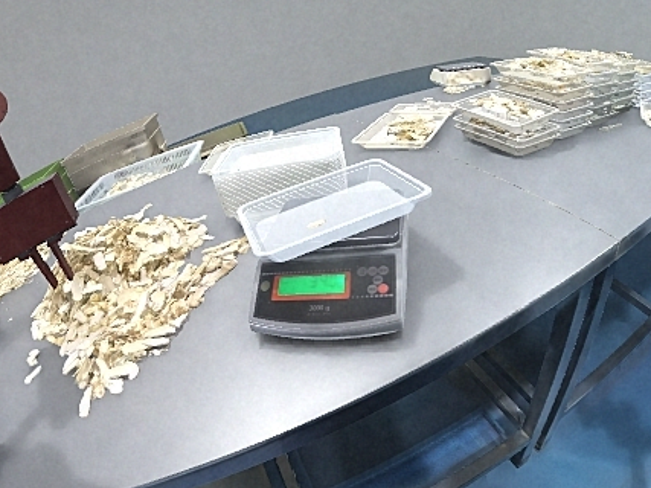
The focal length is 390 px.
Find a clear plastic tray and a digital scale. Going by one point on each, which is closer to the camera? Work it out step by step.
Clear plastic tray: pixel (380, 191), depth: about 55.7 cm
Digital scale: pixel (316, 293), depth: about 46.0 cm
Comparison: 46.0 < 55.7
Closer: digital scale
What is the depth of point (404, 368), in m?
0.403
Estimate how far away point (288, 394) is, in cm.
41.2
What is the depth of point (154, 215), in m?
0.953
